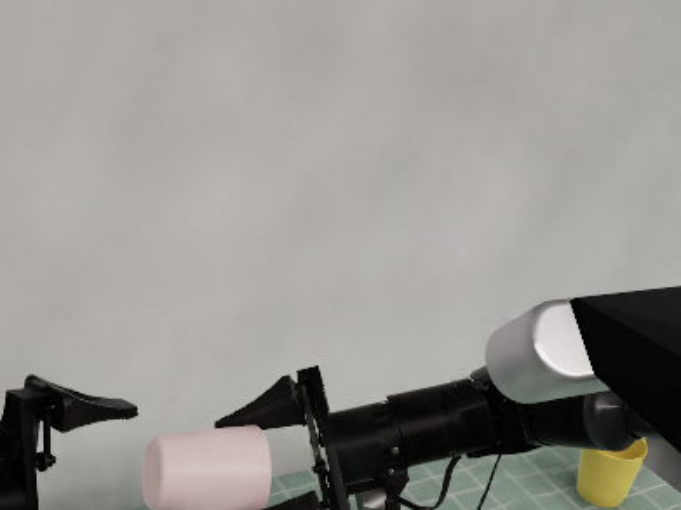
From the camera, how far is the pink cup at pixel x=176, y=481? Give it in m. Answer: 0.657 m.
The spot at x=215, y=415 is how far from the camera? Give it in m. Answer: 1.034 m.
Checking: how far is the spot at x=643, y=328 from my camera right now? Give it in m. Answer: 0.255 m.
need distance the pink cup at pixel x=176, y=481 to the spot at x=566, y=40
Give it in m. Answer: 0.671 m.
